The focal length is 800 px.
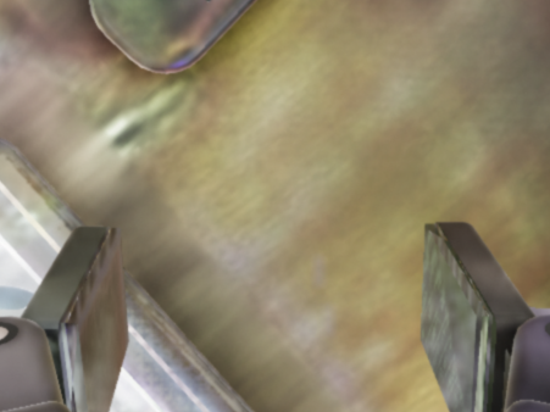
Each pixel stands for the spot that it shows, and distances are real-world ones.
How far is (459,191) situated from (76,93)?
11.5 centimetres

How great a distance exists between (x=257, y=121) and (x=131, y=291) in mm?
60

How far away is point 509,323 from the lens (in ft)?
0.33

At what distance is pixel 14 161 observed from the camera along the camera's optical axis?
199 mm

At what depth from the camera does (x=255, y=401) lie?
248mm

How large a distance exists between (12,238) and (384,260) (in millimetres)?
107

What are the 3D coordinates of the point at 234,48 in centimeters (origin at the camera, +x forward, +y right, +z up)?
(22.2, -1.1, 4.5)

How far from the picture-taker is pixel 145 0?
0.20 metres

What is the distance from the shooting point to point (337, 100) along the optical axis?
0.23 metres

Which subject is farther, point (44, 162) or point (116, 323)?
point (44, 162)

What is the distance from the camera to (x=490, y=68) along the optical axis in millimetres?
229

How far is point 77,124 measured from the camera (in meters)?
0.22

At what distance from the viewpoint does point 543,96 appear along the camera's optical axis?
0.762 ft

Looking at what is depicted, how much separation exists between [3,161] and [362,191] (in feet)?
0.33

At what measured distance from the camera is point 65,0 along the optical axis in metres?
0.22

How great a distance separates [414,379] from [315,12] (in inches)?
4.54

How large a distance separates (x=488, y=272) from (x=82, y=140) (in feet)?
0.47

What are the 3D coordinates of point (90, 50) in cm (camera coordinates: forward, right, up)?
(21.9, -5.1, 4.3)

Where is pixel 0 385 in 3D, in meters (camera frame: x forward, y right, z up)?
(0.080, -0.027, -0.018)
